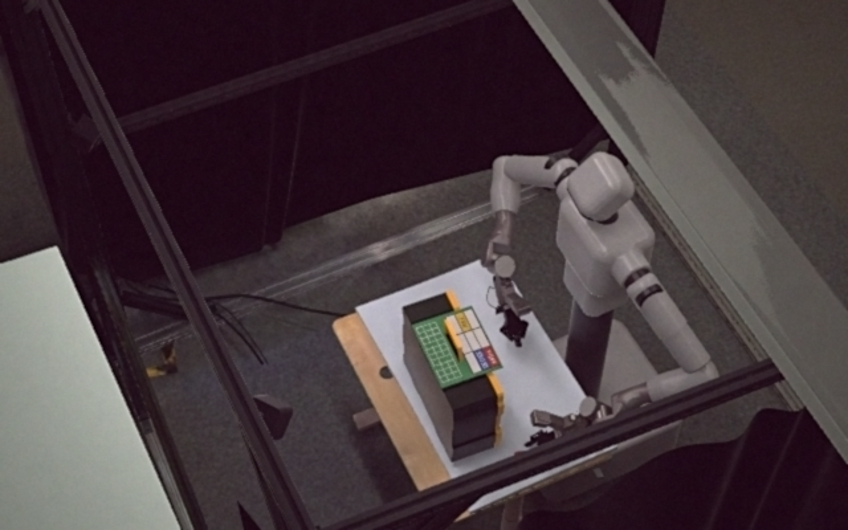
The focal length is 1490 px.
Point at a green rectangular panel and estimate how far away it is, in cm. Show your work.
Position in the image: (477, 342)
Endpoints: (428, 360), (486, 332)
Size in pixels = √((486 − 428)² + (360 − 332)²) = 64 px
Real size ≈ 19.2 cm
Depth = focal length × real size ÷ size in pixels = 1490 × 19.2 ÷ 64 = 447.0 cm
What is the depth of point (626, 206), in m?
4.244
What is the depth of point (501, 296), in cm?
452.7
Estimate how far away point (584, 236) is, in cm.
420.2
